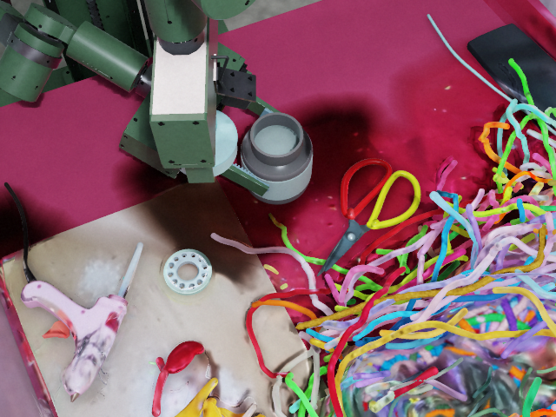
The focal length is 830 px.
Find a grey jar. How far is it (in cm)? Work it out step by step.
Position in the image: (275, 138)
Opposite edges: (240, 158), (312, 158)
Size in the image = 312 - 240 = 72 px
Physical size ≈ 7.8 cm
Depth = focal length · physical size / size in the image = 830 · 7.8 / 72 = 89.9 cm
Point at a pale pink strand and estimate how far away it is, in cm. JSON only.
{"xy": [303, 262], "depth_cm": 91.5}
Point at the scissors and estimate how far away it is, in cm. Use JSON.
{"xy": [353, 226], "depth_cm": 93.6}
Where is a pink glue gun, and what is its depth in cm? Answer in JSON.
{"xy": [88, 326], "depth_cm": 86.0}
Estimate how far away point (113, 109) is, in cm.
101.5
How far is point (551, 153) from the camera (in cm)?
91.3
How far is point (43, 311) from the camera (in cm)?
89.5
